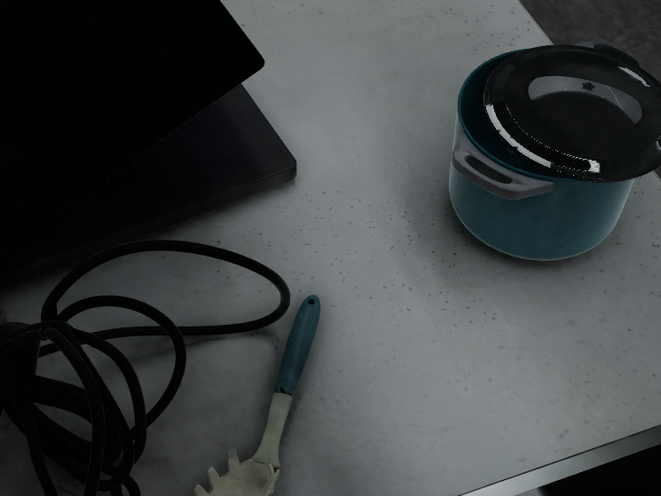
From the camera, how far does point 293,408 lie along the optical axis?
0.531m

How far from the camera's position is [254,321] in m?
0.560

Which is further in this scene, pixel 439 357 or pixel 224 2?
pixel 224 2

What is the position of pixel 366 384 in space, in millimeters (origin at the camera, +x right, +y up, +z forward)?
(20, -76, 541)

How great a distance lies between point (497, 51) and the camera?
2.381ft

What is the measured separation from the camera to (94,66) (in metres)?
0.594

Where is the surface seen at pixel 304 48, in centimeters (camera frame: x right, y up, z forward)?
(-1.9, 14.8, 72.6)

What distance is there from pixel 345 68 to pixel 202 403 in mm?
292

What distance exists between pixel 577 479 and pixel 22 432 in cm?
28.6

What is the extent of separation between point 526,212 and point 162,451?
24.2 centimetres

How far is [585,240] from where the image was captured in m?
0.579

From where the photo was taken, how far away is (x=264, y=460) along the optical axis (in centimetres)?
49.9

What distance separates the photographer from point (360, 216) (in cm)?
62.1

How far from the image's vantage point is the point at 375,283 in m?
0.587

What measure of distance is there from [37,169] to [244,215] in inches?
5.10

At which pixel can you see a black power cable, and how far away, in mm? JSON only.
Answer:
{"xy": [119, 248], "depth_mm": 467}

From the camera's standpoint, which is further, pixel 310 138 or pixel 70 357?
pixel 310 138

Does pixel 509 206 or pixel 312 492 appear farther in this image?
pixel 509 206
